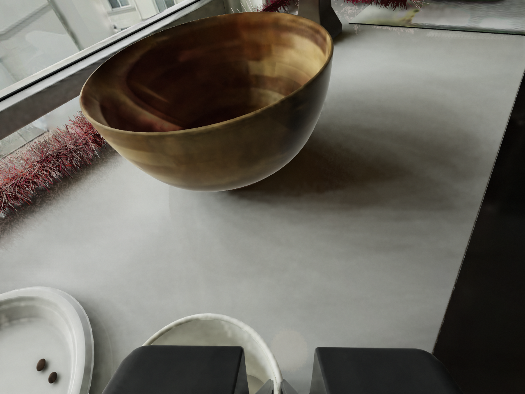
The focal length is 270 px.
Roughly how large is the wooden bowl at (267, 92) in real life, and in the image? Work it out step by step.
True span ≈ 23.1 cm
Opposite edges: (95, 128), (329, 81)
Span in pixels = √((329 − 95)² + (128 − 81)²) = 239 px
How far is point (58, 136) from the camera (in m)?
0.438
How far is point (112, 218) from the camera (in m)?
0.383
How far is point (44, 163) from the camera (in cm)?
43.5
